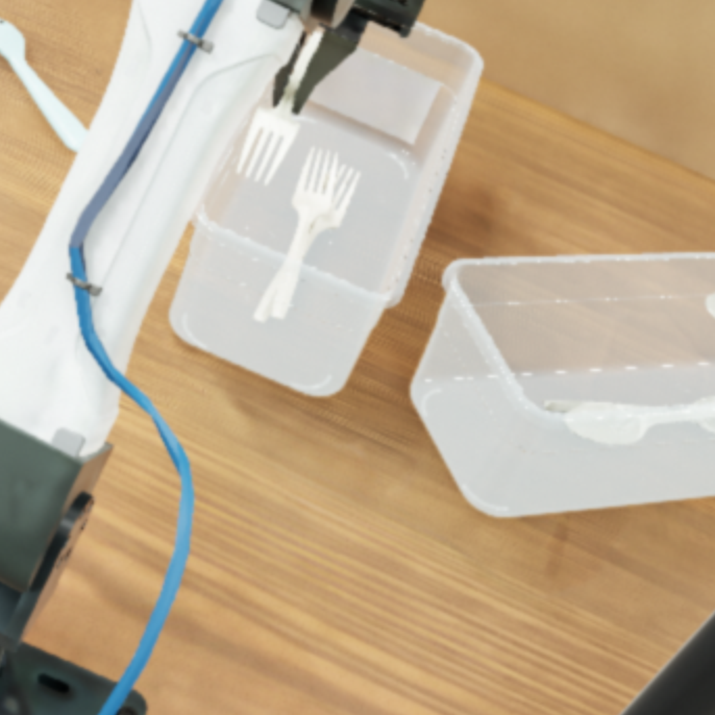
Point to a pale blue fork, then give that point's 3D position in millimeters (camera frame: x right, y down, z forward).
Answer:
(57, 117), at (-203, -163, 1128)

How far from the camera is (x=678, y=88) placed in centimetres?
133.6

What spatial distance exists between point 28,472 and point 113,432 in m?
0.29

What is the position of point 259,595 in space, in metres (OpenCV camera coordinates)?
(-0.053, 0.128, 0.902)

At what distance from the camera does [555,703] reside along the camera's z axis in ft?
3.02

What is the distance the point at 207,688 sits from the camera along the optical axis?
84.6 cm

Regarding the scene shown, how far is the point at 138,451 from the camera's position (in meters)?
0.95

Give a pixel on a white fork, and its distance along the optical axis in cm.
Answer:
(278, 115), 99.0 cm

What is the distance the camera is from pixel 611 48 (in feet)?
4.36

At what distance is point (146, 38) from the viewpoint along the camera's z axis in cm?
65.1

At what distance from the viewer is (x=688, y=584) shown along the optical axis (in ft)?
3.36

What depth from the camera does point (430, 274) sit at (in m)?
1.16

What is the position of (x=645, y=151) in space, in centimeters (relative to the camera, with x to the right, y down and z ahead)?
(22.9, -16.5, 137.1)
